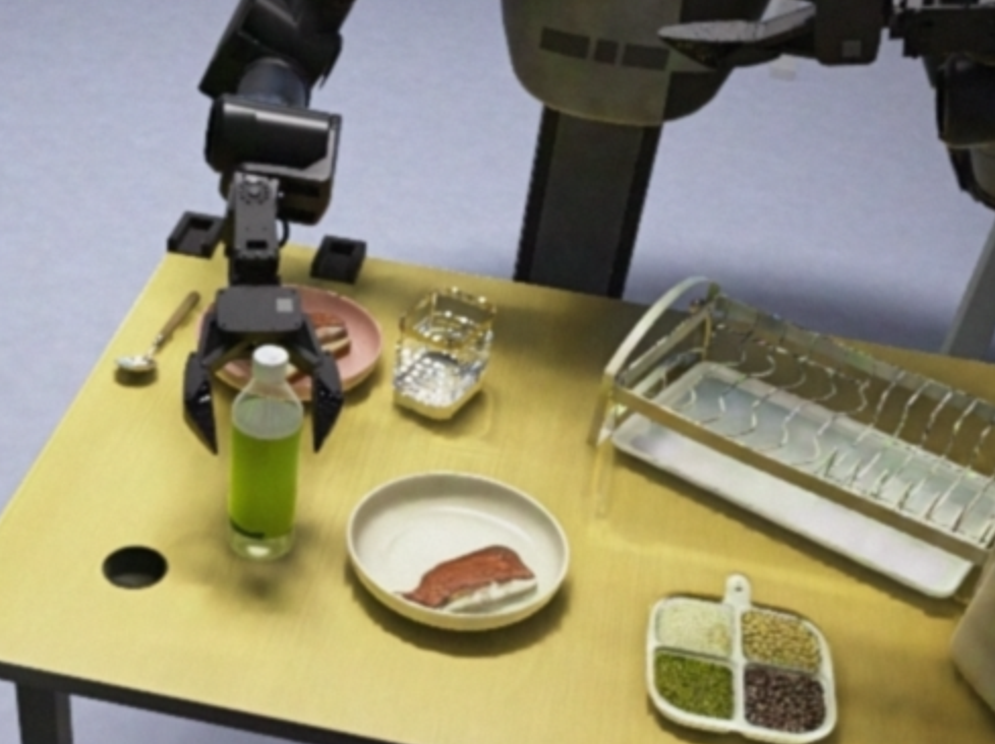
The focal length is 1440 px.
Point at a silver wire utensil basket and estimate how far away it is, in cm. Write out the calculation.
Location: (424, 381)
Opposite edges: (431, 416), (452, 288)
Size in the image = sqrt((452 - 431)^2 + (416 - 288)^2) = 130 px
Real size: about 14.6 cm
Distance = focal length * real size / size in the image = 1440 * 14.6 / 130 = 161.7 cm
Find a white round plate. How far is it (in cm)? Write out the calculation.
Location: (381, 535)
Opposite edges: (348, 529), (565, 572)
Size in the image = sqrt((565 - 348)^2 + (572 - 529)^2) = 221 px
Real size: about 21.0 cm
Distance = focal length * real size / size in the image = 1440 * 21.0 / 221 = 136.8 cm
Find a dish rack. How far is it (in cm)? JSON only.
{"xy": [955, 545], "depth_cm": 134.4}
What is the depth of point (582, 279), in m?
1.904
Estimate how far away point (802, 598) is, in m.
1.386
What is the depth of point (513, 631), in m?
1.321
